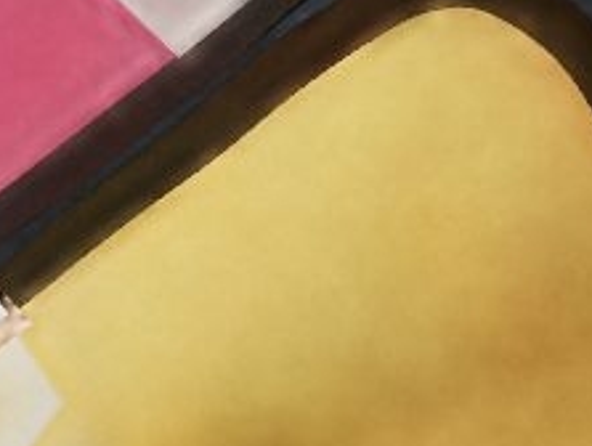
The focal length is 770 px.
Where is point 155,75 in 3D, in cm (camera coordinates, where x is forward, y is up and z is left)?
(14.3, 2.6, 2.5)

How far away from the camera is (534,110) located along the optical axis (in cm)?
14.1

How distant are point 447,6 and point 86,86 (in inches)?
2.59

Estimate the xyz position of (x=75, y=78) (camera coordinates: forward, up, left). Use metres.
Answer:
(0.144, 0.025, 0.039)

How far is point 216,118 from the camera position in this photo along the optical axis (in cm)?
14.2

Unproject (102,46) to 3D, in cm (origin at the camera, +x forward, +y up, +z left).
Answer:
(14.4, 3.1, 3.5)

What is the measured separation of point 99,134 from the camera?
143mm

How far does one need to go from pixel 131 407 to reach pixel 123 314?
0.017m

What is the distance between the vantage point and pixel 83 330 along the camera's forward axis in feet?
0.465

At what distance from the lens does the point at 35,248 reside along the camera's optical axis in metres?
0.142

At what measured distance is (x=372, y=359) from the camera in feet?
0.458

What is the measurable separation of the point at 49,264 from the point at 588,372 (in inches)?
3.99

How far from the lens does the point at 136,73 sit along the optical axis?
0.144 meters

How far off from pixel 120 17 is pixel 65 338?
5.9 centimetres

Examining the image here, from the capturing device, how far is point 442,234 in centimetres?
14.0

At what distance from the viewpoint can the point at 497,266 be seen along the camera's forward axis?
14.0cm
